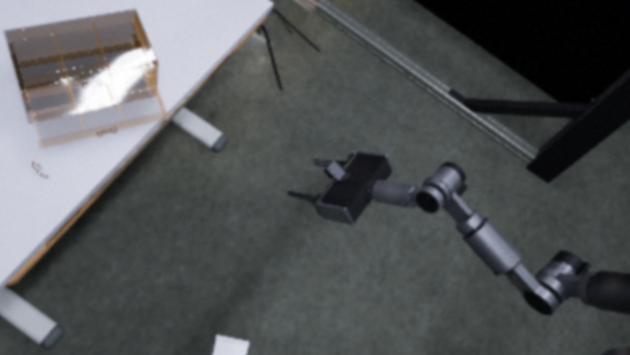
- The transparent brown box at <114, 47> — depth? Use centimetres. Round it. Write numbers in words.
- One hundred eleven centimetres
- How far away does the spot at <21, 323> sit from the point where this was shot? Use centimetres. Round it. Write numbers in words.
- One hundred forty-seven centimetres
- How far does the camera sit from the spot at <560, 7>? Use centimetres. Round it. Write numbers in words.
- One hundred ninety-one centimetres
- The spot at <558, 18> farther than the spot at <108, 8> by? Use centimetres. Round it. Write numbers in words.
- Sixty-seven centimetres
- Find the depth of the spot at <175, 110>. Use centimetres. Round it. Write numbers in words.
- One hundred twenty-two centimetres
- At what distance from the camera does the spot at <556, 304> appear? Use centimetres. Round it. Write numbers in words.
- One hundred sixteen centimetres
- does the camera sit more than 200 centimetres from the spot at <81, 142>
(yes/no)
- No
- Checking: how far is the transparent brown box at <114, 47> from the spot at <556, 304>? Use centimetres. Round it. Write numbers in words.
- Ninety-two centimetres
